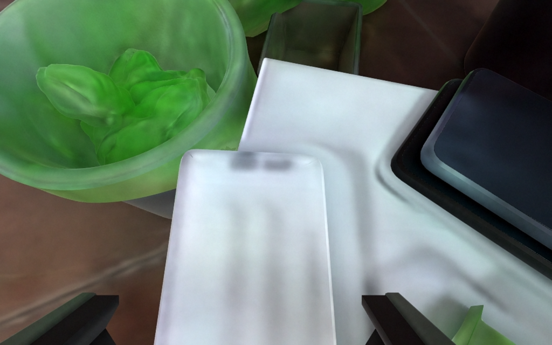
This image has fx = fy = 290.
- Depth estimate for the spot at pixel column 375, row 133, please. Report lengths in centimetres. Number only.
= 16.7
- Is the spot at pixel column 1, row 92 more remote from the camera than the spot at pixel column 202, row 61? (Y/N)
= N
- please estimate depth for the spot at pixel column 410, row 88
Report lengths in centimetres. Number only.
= 18.1
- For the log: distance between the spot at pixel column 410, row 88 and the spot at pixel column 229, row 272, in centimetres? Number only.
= 15.4
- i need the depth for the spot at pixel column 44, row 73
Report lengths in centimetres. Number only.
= 26.9
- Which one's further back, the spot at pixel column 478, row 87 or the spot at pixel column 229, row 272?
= spot at pixel column 478, row 87
